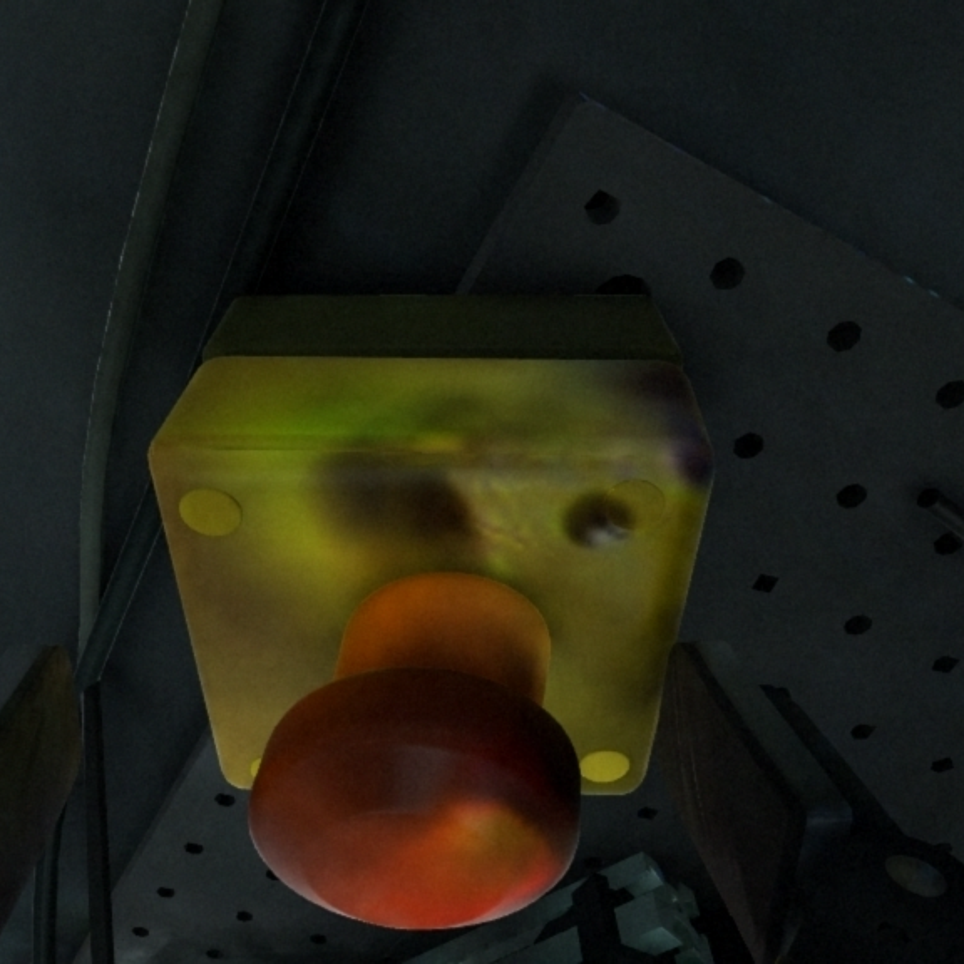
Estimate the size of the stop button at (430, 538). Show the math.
Actual size ≈ 9.5 cm
Endpoints: (430, 294), (430, 928)
Size in pixels = 928 − 294 = 634 px
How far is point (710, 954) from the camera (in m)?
0.229
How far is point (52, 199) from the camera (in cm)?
15.4
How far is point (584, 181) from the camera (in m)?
0.139
